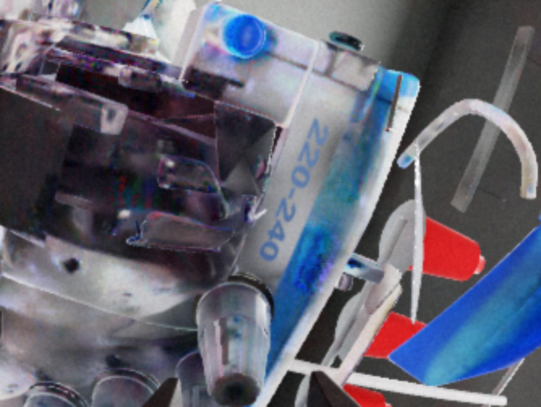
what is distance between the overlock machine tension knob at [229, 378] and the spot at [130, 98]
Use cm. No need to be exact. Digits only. 9
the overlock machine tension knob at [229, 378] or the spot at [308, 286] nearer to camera overlock machine tension knob at [229, 378]
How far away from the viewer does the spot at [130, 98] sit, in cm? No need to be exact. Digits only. 14
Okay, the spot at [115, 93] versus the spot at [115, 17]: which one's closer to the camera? spot at [115, 93]
